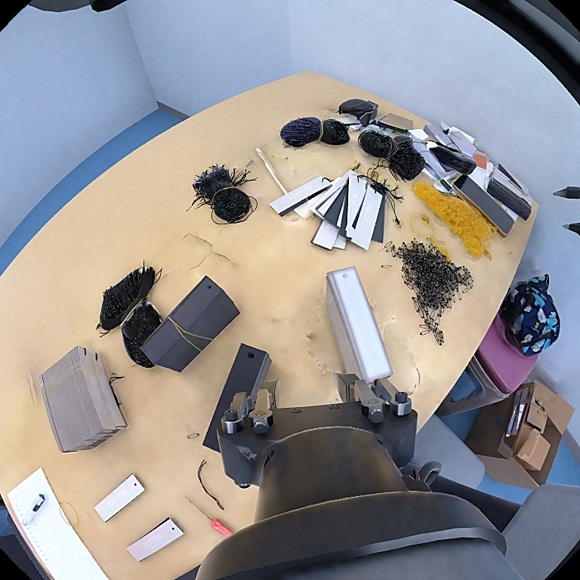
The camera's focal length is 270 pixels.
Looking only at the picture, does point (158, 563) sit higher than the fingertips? no
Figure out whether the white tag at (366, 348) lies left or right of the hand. right
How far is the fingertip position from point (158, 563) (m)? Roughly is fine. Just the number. 0.41
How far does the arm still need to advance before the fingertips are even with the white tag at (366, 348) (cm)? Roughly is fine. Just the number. 4
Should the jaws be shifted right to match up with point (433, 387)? yes
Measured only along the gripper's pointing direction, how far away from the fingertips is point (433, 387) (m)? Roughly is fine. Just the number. 0.11
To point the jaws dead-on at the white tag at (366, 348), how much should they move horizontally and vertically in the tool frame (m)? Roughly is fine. right: 0.06 and up: 0.02
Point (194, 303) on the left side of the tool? yes
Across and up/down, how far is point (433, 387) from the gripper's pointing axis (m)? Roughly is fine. right: 0.19 and down: 0.06
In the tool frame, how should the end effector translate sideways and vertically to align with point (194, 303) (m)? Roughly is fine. left: 0.13 and up: 0.06
